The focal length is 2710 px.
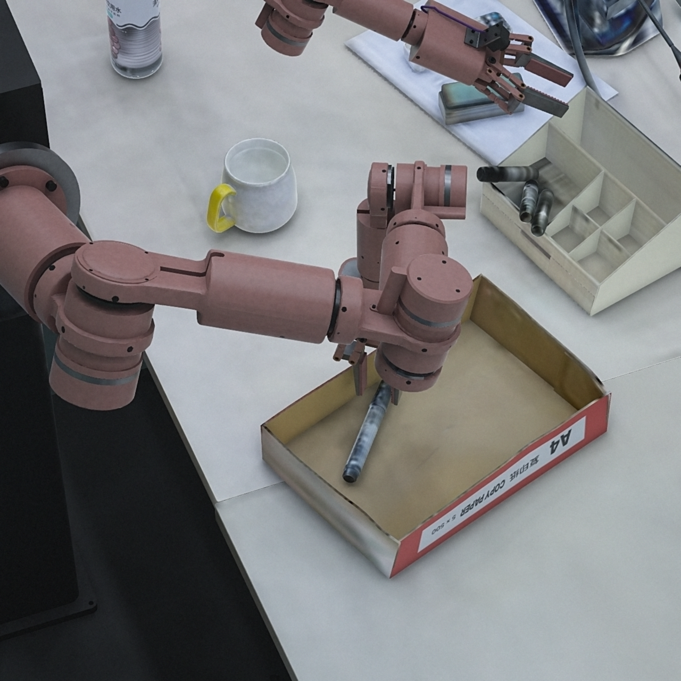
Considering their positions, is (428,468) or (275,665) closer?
(428,468)

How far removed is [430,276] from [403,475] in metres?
0.56

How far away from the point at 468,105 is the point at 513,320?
1.254 ft

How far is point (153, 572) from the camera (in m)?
3.53

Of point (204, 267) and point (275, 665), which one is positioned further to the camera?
point (275, 665)

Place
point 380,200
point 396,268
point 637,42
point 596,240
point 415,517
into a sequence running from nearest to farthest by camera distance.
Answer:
1. point 396,268
2. point 380,200
3. point 415,517
4. point 596,240
5. point 637,42

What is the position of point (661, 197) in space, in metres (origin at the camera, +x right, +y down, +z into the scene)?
(0.388, -0.173, 3.281)

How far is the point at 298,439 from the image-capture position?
3.11 m

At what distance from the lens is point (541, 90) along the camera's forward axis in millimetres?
3481

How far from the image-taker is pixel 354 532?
9.812 feet

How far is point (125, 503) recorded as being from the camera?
142.05 inches

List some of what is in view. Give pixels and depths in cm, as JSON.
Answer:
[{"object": "white mug", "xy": [267, 166], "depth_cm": 334.5}, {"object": "clear water bottle", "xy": [146, 48], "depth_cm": 345.7}, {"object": "dark cylinder", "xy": [531, 193], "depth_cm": 326.7}, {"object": "black marker", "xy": [536, 225], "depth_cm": 320.9}]

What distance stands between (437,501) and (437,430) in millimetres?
103

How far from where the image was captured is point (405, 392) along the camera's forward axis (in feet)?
10.34

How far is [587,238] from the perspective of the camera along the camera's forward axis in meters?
3.22

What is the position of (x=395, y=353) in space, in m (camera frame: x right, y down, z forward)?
(0.052, 0.012, 2.601)

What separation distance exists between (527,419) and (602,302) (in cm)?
19.5

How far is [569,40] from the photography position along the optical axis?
3.54 m
